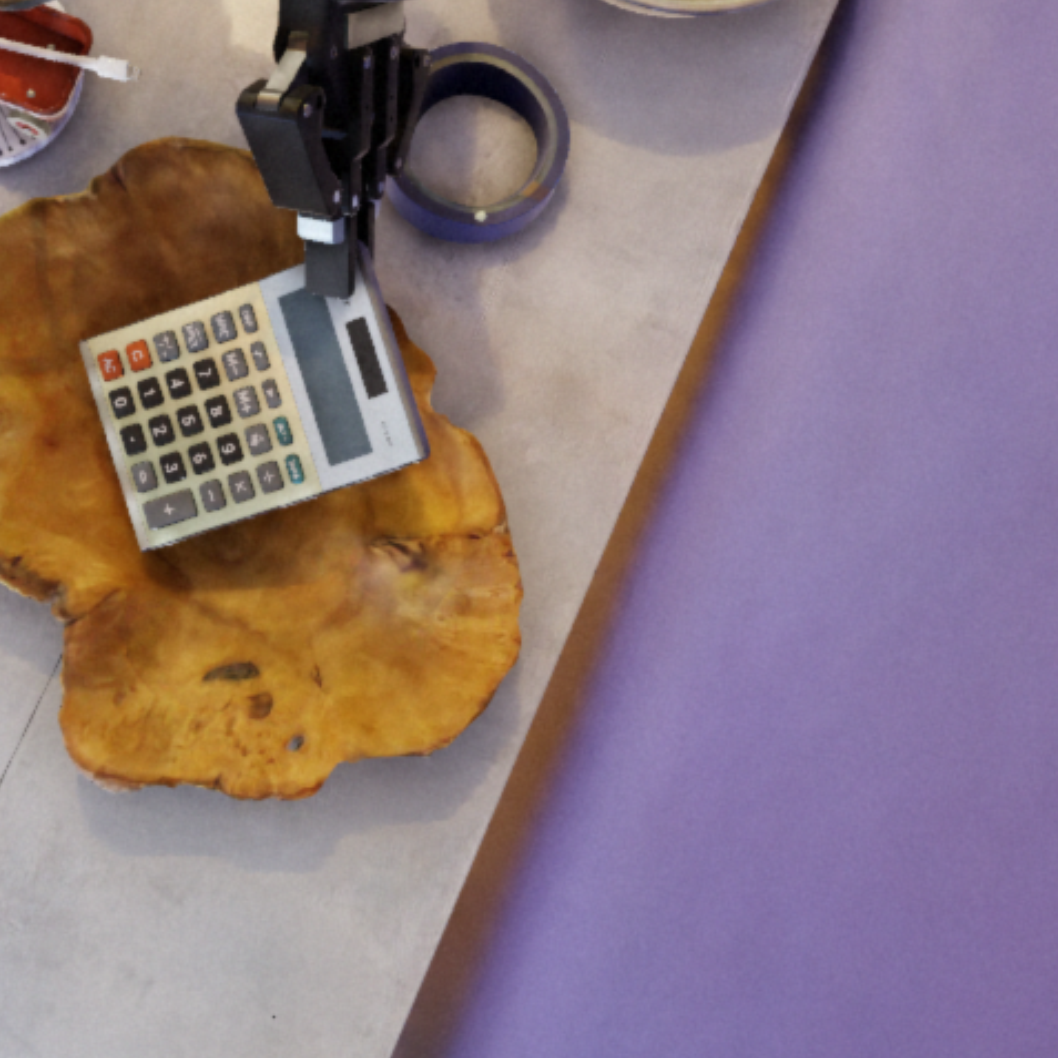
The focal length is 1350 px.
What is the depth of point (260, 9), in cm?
69.1
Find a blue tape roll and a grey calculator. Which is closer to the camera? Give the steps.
Blue tape roll: pixel (548, 118), depth ≈ 67.9 cm
Grey calculator: pixel (285, 395), depth ≈ 60.2 cm
Compare the depths: 60.2 < 67.9
Answer: grey calculator
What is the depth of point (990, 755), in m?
0.302
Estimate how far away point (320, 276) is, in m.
0.585
